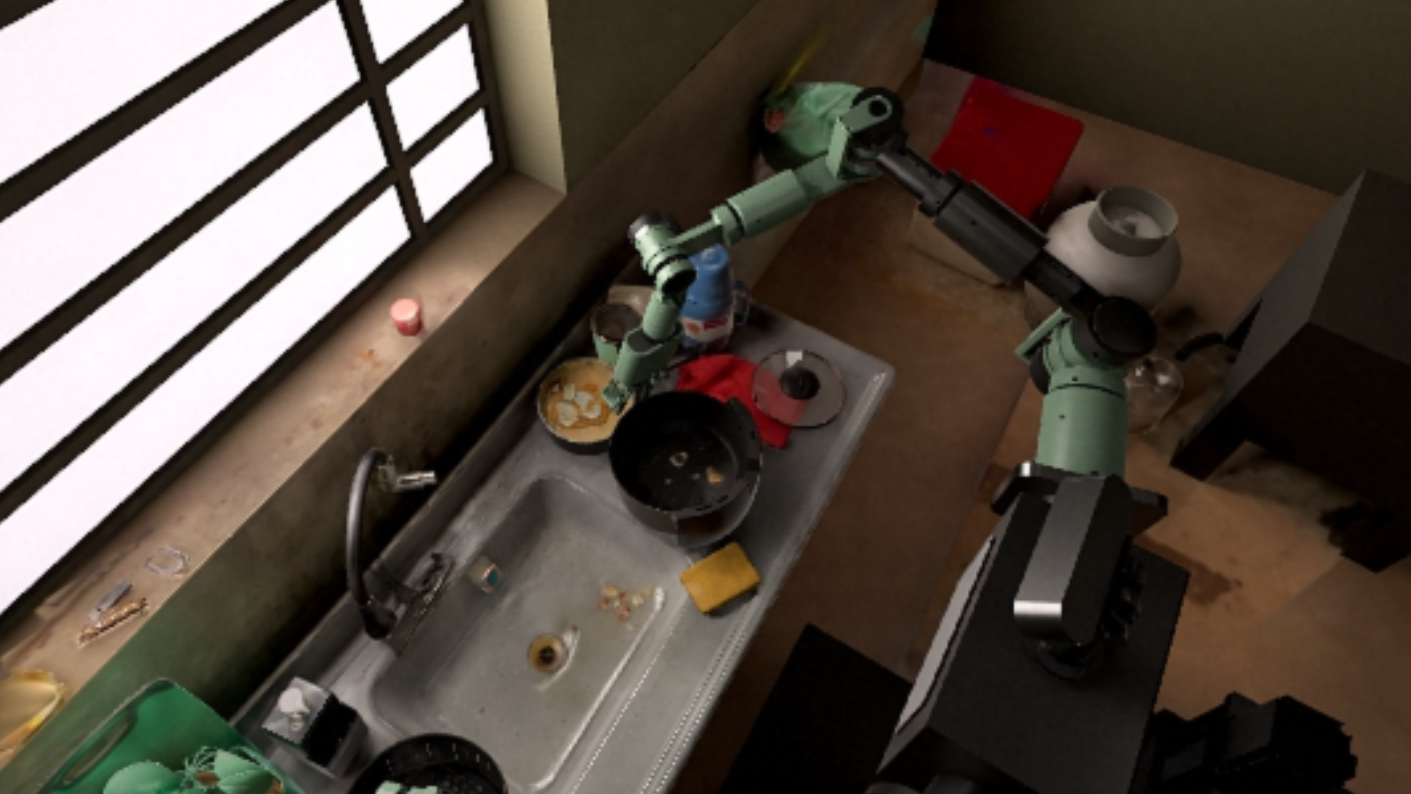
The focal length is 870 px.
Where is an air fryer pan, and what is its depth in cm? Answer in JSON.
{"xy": [676, 448], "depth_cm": 152.5}
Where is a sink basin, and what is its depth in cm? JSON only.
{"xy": [499, 678], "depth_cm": 141.0}
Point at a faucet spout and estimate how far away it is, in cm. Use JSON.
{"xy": [387, 620], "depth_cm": 119.2}
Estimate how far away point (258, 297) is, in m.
1.147
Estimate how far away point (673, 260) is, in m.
1.149
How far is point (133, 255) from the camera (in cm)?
96.6
